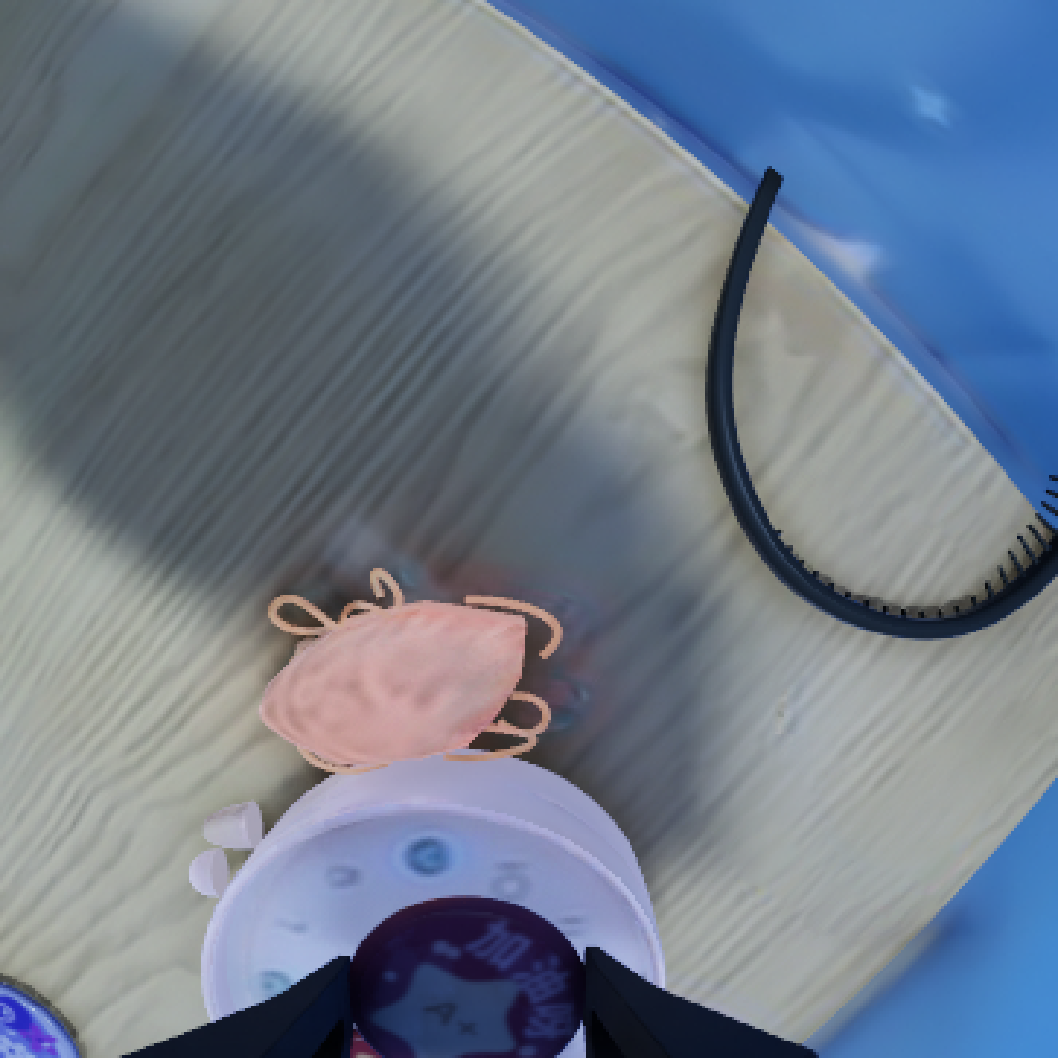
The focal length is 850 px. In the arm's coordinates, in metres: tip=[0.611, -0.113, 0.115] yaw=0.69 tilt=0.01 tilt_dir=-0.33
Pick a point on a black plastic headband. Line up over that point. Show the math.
Black plastic headband: at (785, 572)
Going straight down, the gripper lands at: (468, 889)
Offset right in the picture ≈ 0.080 m
Offset up in the picture ≈ 0.077 m
Picture right, in the arm's axes = (cos(yaw), sin(yaw)) = (cos(0.69), sin(0.69)) = (0.771, 0.637)
Picture up, in the arm's axes = (-sin(yaw), cos(yaw)) = (-0.637, 0.771)
Move = offset right × picture right + offset up × picture up = 0.080 × (0.771, 0.637) + 0.077 × (-0.637, 0.771) = (0.013, 0.110) m
Target = tip + move = (0.611, -0.113) + (0.013, 0.110) = (0.624, -0.003) m
Distance to move = √(0.013² + 0.110²) = 0.111 m
Lined up to begin with (within 0.02 m)? 0.111 ≥ 0.02, so no
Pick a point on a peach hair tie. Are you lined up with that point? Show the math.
Peach hair tie: at (354, 663)
Going straight down, the gripper lands at: (468, 889)
Offset right in the picture ≈ -0.025 m
Offset up in the picture ≈ 0.057 m
Picture right, in the arm's axes = (cos(yaw), sin(yaw)) = (cos(0.69), sin(0.69)) = (0.771, 0.637)
Picture up, in the arm's axes = (-sin(yaw), cos(yaw)) = (-0.637, 0.771)
Move = offset right × picture right + offset up × picture up = -0.025 × (0.771, 0.637) + 0.057 × (-0.637, 0.771) = (-0.056, 0.028) m
Target = tip + move = (0.611, -0.113) + (-0.056, 0.028) = (0.555, -0.085) m
Distance to move = √((-0.056)² + 0.028²) = 0.063 m
Lined up (within 0.02 m)? 0.063 ≥ 0.02, so no
